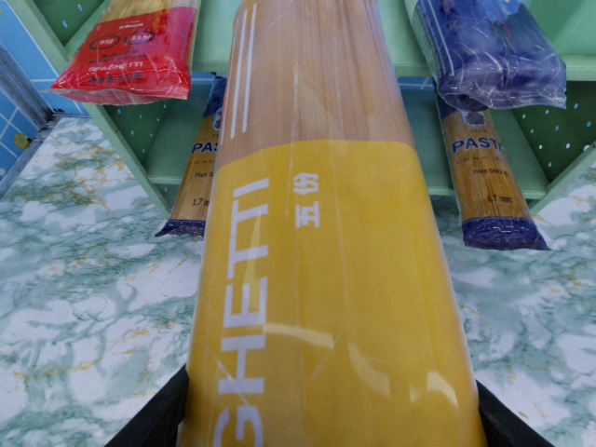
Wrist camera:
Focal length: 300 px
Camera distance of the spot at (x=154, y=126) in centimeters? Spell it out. Forty-one centimetres.
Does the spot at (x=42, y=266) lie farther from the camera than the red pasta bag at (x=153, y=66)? Yes.
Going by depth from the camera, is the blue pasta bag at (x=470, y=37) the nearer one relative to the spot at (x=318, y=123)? No.
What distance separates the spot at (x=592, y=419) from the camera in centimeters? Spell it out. Thirty-four centimetres.
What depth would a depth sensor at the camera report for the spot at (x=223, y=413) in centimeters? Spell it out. Eight centimetres.
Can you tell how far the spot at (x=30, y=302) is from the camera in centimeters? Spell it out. Forty-two centimetres.
